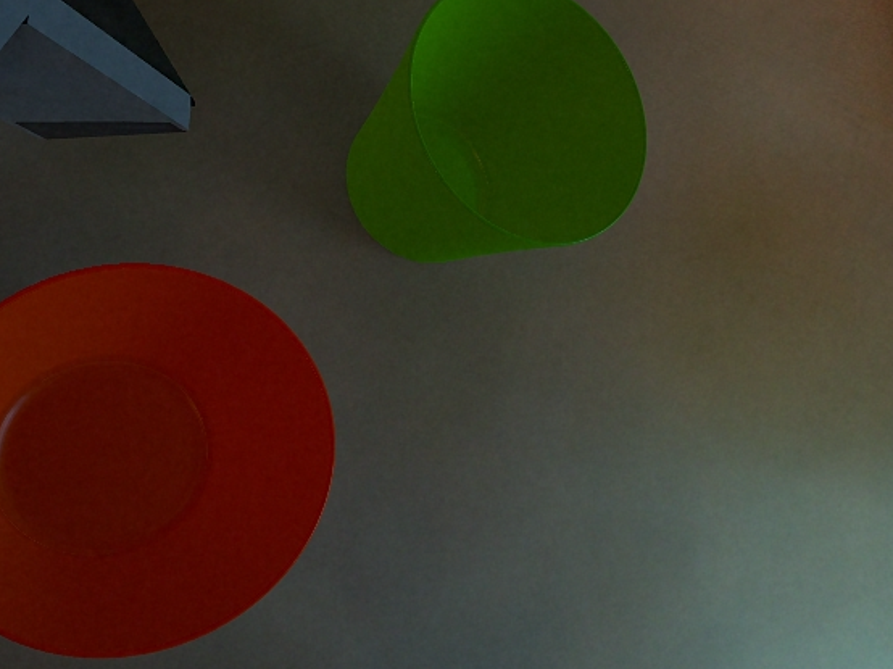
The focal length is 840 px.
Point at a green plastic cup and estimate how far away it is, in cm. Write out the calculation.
Location: (550, 137)
Edge pixels: (440, 262), (584, 8)
Apparent span = sqrt((584 - 440)^2 + (262 - 8)^2) = 292 px
True span ≈ 9.2 cm
Depth = focal length * true span / apparent span = 840 * 9.2 / 292 = 26.5 cm
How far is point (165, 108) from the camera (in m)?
0.133
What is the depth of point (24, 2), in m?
0.103
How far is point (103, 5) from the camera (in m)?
0.119
